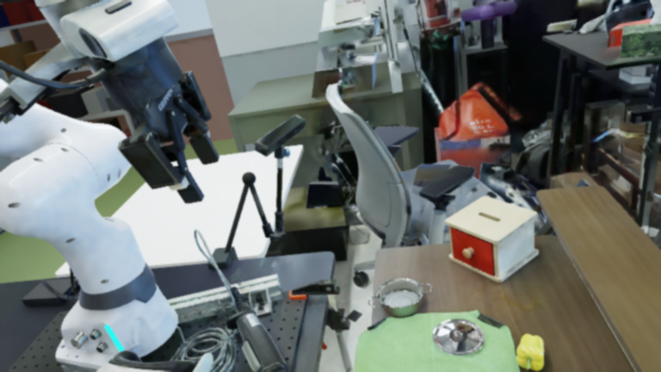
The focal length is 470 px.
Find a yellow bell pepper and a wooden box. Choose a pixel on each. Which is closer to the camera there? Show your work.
Yellow bell pepper: at (528, 344), depth ~ 81.4 cm
Wooden box: at (484, 225), depth ~ 105.0 cm
Compare the depths: 81.4 < 105.0
Closer to the camera: yellow bell pepper
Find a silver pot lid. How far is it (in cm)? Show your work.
Position in the image: (449, 338)
Opposite edges: (433, 337), (484, 337)
Size in pixels = 484 - 433 = 51 px
Actual size ~ 9.7 cm
Distance from the camera = focal length * actual size / size in pixels = 470 * 9.7 / 51 = 89.4 cm
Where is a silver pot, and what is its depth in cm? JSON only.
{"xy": [391, 300], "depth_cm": 104.7}
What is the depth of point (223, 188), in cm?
173.3
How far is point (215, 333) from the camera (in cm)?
89.4
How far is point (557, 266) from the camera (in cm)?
105.1
